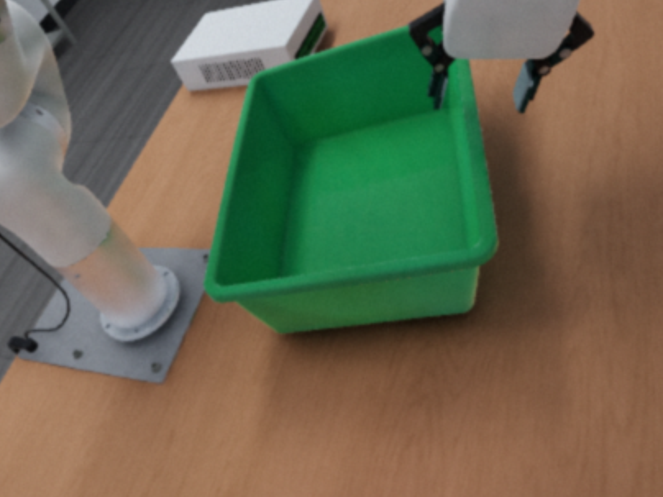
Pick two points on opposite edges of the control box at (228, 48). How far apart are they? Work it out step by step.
Physical size ≈ 30.2 cm
Edge pixels: (172, 59), (326, 29)
Size in the image = √((326 − 172)² + (59 − 29)²) = 157 px
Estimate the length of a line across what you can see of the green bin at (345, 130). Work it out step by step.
Physical size ≈ 29.9 cm
Edge pixels: (223, 193), (487, 163)
Size in the image = √((487 − 223)² + (193 − 163)²) = 266 px
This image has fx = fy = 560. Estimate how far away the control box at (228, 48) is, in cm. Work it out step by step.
Depth = focal length × physical size / size in the image = 560 × 30.2 / 157 = 107.7 cm
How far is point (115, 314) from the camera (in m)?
0.749
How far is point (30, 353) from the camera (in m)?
0.855
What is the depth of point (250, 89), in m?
0.805
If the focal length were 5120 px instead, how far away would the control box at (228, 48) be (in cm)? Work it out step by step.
Depth = focal length × physical size / size in the image = 5120 × 30.2 / 157 = 984.9 cm
